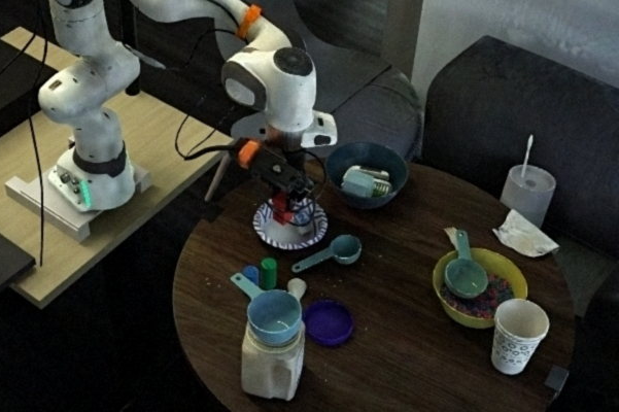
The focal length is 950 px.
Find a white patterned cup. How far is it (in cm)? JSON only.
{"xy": [519, 316], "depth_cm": 170.4}
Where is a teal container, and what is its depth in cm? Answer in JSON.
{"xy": [283, 317], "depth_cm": 163.6}
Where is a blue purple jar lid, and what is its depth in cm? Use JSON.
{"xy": [337, 327], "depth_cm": 178.9}
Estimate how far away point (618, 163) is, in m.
2.64
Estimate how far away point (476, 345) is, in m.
1.76
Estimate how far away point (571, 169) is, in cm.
273.4
